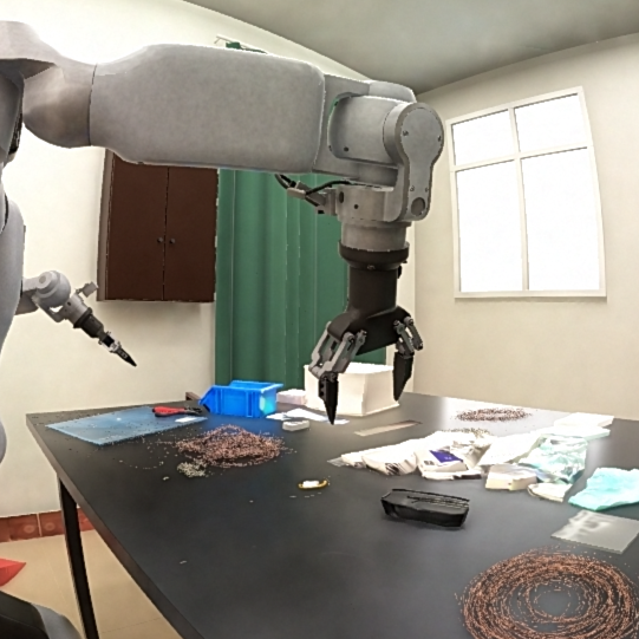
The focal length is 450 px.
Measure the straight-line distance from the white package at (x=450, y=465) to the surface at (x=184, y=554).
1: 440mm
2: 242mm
1
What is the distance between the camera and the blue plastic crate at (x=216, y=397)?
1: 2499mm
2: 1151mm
2
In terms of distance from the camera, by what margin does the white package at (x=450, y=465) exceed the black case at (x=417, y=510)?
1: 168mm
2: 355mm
1
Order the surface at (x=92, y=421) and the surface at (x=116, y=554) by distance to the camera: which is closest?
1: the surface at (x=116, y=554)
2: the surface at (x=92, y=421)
1
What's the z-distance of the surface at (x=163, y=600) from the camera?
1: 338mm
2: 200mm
1
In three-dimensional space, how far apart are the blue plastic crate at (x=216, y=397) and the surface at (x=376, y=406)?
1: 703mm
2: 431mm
2
